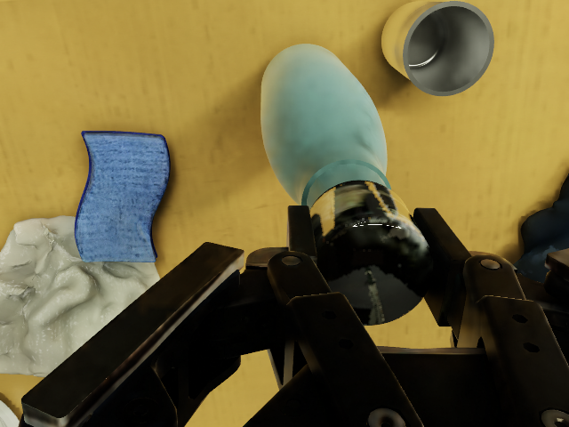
How far off is point [36, 396] from whoever took this picture? 76 mm
Point [508, 88] vs point [329, 211]: how much deeper into the scene is the first? 258 mm
distance camera the metal cup located at [422, 35] 391 mm
Does point [385, 341] lie farther from the camera than point [214, 265]? (yes/no) yes
Point [506, 154] — depth? 438 mm
What's the camera's distance to point [554, 76]? 411 mm
